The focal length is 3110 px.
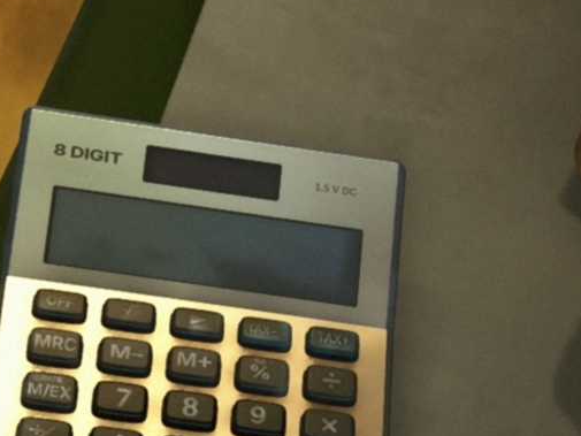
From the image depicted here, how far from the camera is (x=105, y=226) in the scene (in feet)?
2.62

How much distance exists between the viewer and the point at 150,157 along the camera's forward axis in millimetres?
811

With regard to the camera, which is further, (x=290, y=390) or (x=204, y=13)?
(x=204, y=13)

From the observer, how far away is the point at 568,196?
86.5 centimetres

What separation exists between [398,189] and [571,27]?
0.12 meters

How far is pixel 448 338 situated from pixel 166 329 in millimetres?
82

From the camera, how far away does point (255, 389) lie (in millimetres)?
777

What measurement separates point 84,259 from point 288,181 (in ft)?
0.20

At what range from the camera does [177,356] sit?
779 mm

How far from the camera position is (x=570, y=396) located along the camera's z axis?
32.15 inches

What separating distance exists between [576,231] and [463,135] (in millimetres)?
44

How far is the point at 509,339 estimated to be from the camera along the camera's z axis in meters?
0.83

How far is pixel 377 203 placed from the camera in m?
0.81

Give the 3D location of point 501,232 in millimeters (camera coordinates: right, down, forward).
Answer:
(58, 4, 851)

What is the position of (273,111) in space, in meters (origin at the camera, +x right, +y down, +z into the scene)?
(-0.005, -0.030, 0.867)

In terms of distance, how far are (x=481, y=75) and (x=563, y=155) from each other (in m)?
0.04

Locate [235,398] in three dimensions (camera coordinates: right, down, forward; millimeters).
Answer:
(-14, 45, 777)

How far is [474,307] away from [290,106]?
8.3 cm

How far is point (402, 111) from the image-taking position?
875 millimetres
